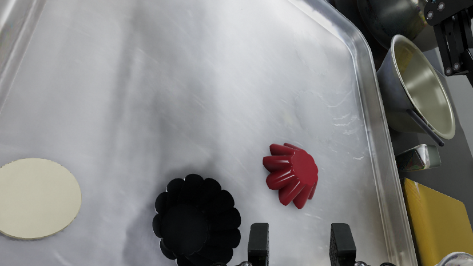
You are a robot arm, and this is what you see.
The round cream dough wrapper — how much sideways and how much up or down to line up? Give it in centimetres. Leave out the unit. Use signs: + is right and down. [-14.4, -0.5]
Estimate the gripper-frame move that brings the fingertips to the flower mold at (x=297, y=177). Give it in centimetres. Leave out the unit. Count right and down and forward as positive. [0.6, 4.7, 14.6]
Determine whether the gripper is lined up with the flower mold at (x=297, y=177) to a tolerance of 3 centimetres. no
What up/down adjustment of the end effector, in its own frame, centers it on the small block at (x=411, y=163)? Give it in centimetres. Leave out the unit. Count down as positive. 11.5
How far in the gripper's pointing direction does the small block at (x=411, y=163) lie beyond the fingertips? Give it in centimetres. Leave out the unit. 30.8
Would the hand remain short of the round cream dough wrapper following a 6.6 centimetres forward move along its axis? no
